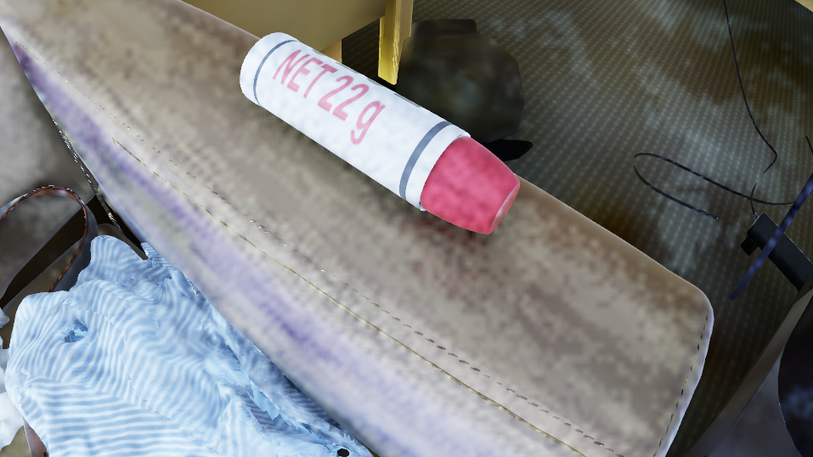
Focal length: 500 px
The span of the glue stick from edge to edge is 3.4 cm.
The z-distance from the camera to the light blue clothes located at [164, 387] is 30.3 cm.
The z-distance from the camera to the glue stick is 19.9 cm.
